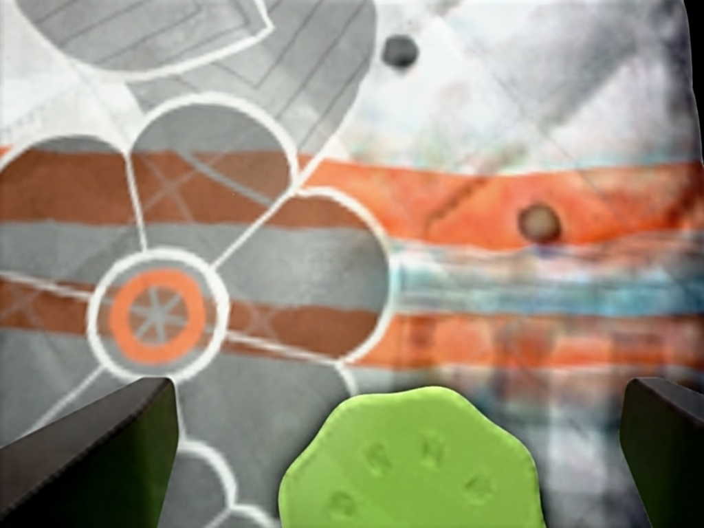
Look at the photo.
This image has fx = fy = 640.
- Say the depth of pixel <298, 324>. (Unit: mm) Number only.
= 125
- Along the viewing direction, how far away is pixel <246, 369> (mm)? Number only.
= 123
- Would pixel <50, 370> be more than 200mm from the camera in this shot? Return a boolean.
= false
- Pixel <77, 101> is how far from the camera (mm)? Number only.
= 137
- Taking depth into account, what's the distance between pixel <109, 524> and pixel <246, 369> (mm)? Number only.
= 56
